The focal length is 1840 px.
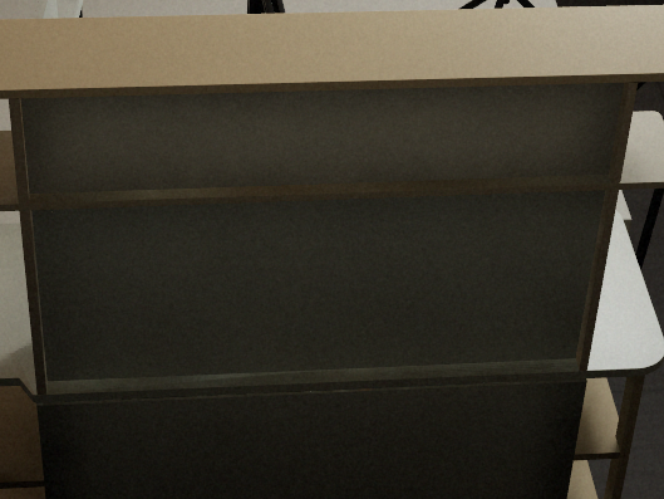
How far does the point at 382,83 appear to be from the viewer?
176.8 cm

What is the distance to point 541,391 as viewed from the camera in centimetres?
205.4

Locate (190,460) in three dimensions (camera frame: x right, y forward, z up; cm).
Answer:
(-15.9, 207.1, -23.7)

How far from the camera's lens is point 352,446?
208.2 centimetres

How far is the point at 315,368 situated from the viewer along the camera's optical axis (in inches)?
79.96

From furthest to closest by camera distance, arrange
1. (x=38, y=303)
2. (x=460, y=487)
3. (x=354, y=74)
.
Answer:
1. (x=460, y=487)
2. (x=38, y=303)
3. (x=354, y=74)

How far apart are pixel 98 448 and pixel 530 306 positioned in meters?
0.501

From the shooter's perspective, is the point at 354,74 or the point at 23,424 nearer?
the point at 354,74

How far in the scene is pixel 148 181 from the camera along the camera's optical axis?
72.26 inches

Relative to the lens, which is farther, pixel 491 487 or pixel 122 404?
pixel 491 487

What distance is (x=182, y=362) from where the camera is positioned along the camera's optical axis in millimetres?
2006

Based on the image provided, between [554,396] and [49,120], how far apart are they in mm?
660

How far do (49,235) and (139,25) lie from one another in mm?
235

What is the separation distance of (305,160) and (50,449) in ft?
1.525

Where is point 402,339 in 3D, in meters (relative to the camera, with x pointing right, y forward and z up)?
(0.077, 2.015, -0.099)

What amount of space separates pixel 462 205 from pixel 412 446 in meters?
0.334

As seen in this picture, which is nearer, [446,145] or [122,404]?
[446,145]

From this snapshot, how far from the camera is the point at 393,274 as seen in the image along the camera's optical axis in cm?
195.2

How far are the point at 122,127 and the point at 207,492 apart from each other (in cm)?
51.0

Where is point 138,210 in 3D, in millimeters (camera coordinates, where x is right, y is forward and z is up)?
(-195, 1866, 39)

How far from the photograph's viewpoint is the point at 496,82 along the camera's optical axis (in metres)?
1.780

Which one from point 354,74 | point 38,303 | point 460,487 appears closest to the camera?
point 354,74

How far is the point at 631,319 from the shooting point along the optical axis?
6.935ft
